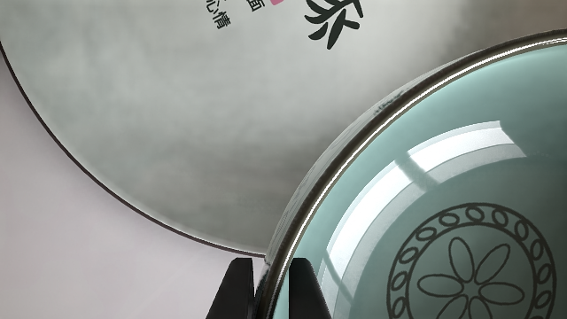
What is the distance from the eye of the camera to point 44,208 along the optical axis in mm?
203

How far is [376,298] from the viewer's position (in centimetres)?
14.5

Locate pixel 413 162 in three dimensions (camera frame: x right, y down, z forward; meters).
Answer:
(0.028, 0.001, 0.140)

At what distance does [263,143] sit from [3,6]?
0.082 m

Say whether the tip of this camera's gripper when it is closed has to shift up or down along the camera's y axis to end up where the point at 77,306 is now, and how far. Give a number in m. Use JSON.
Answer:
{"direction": "down", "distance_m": 0.025}

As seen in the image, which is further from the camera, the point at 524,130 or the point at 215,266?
the point at 215,266

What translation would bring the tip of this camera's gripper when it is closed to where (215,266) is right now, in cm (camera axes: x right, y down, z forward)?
(-2.0, 1.4, 9.8)

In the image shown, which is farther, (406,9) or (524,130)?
(406,9)

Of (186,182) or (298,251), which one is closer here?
(298,251)

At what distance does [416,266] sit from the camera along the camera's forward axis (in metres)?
0.147

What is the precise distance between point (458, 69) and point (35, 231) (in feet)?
0.497

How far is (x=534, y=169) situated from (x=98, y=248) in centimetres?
13.1

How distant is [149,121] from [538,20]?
12.3 centimetres

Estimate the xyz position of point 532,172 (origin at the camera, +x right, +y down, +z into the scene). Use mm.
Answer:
(55, 3, 146)

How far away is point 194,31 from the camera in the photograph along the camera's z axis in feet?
0.659

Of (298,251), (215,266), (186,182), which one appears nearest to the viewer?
(298,251)

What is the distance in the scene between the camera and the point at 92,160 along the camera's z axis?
17.6 cm

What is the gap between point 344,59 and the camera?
207mm

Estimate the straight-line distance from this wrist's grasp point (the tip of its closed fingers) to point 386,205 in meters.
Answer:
0.040

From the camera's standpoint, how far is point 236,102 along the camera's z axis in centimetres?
20.3

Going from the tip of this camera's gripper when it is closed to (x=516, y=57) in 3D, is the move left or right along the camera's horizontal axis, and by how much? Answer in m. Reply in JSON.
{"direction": "right", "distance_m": 0.038}

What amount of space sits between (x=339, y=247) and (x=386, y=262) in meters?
0.013

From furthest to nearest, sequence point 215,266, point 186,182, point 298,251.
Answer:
point 215,266 > point 186,182 > point 298,251

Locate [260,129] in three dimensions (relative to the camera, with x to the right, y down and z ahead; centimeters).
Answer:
(-0.7, -0.9, 20.4)

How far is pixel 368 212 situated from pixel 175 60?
0.089 meters

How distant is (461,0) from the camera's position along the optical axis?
211mm

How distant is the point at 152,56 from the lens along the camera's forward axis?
0.199m
